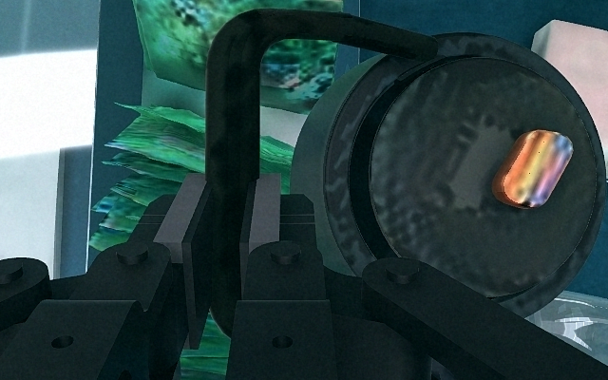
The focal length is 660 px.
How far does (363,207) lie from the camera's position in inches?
8.73

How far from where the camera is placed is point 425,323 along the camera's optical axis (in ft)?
0.29

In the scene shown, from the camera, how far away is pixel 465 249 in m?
0.17

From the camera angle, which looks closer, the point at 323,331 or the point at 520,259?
the point at 323,331

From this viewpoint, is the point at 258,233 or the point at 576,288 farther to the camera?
the point at 576,288

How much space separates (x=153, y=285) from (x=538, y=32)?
319mm

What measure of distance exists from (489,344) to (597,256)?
12.27 inches

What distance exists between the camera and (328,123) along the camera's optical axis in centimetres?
17.7

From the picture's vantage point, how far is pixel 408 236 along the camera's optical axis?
0.17m

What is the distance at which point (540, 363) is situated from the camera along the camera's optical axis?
81 mm

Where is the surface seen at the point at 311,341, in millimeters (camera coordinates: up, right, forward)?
(-18, 1, 77)

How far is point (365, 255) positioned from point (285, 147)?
0.15 metres

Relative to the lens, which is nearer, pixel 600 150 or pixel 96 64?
pixel 600 150

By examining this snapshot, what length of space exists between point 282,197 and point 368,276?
0.05 m

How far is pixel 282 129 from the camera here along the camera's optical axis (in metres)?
0.36

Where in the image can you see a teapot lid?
[513,181]

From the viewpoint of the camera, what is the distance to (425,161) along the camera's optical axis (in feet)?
0.56

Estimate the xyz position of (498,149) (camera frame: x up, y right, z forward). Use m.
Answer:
(0.011, 0.051, 0.174)
